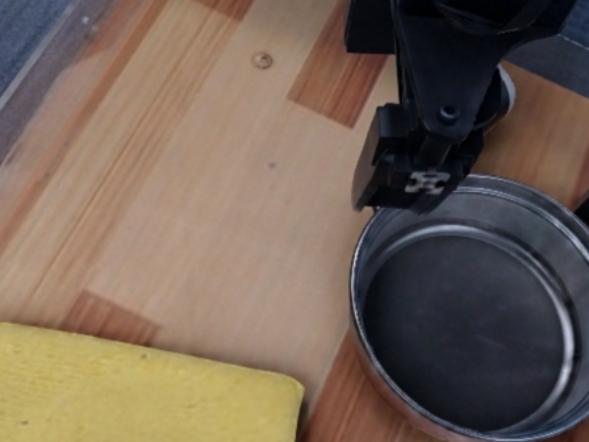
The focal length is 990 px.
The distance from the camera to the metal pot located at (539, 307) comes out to 37cm.
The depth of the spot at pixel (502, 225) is 38cm.
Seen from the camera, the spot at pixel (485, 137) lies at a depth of 41cm.
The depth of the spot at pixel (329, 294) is 36cm.
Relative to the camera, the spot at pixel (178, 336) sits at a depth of 34cm.
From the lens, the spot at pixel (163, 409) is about 32cm away.
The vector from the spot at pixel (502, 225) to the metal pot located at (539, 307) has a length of 3cm.
